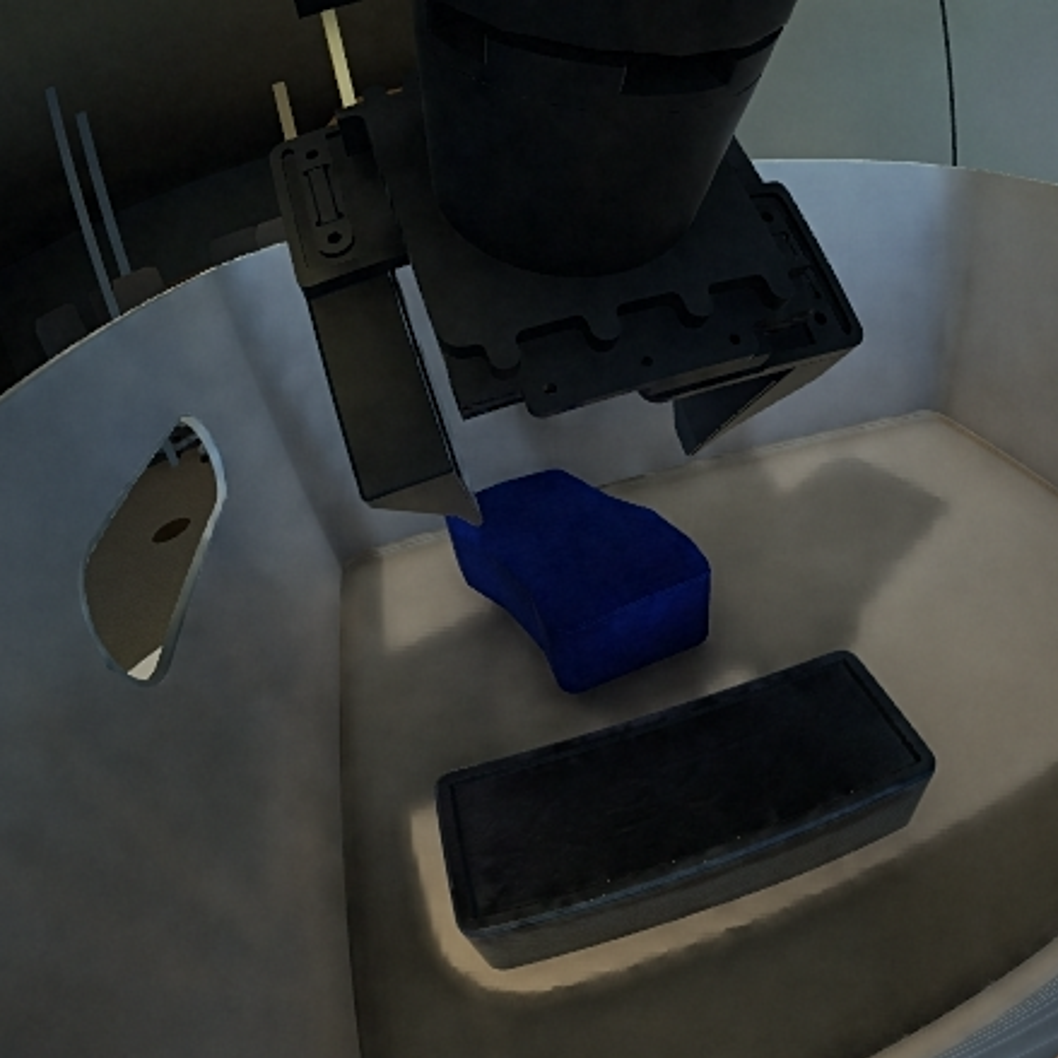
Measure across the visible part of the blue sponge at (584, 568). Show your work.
Physical size ≈ 6.7 cm
Edges: (521, 626), (651, 508)
Size in the image = sqrt((651 - 521)^2 + (626 - 508)^2) = 176 px
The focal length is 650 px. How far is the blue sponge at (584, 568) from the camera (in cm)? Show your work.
Depth = focal length * physical size / size in the image = 650 * 6.7 / 176 = 24.7 cm
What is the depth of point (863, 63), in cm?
59.0
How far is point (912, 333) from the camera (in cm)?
31.2
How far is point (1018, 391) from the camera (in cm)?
26.9
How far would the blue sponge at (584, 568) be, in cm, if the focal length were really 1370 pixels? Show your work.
Depth = focal length * physical size / size in the image = 1370 * 6.7 / 176 = 52.2 cm
